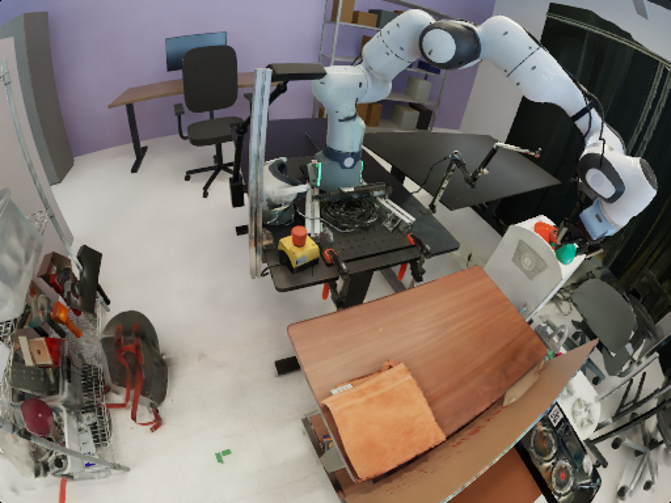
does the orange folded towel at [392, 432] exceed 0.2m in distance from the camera yep
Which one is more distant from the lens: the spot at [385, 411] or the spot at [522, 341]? The spot at [522, 341] is farther.
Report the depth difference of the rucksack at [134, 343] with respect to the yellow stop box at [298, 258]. Around 0.33m deeper.
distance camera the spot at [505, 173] Somewhere near 1.50m.
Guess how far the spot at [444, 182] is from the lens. It's 0.91m away.
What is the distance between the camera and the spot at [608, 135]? Around 0.37m.
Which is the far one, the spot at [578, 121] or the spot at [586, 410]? It would be the spot at [586, 410].
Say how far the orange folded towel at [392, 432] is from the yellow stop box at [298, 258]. Around 0.43m.
